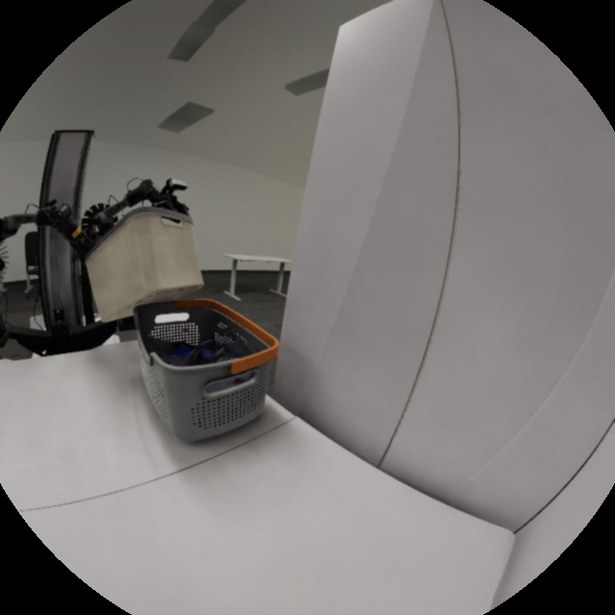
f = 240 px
For this image, determine the depth of point (x=405, y=369). Answer in inches. Tell me briefly.
15.6 inches.
Find the distance between the beige box near (x=166, y=252) and the camera. Answer in inches. Tell me briefly.
Estimated at 20.6 inches.
How far away from the viewer does the grey plastic basket near (x=178, y=387) sit? Answer in inches. Tell me briefly.
Somewhere near 13.8 inches.
I want the one farther from the camera, point (x=450, y=466) or point (x=95, y=354). Tell me briefly.
Point (x=95, y=354), it's more distant.
Judging from the image, how far is the grey plastic basket near (x=178, y=387) from the beige box near (x=166, y=252)? Answer in inches. Tell me briefly.
Around 13.6 inches.
Determine the distance from point (x=317, y=551) to point (x=450, y=466). Answer in inches. Tell me briefly.
About 11.4 inches, straight-line.
distance camera point (x=509, y=459)
Answer in inches. Tell me briefly.
Roughly 10.5 inches from the viewpoint.
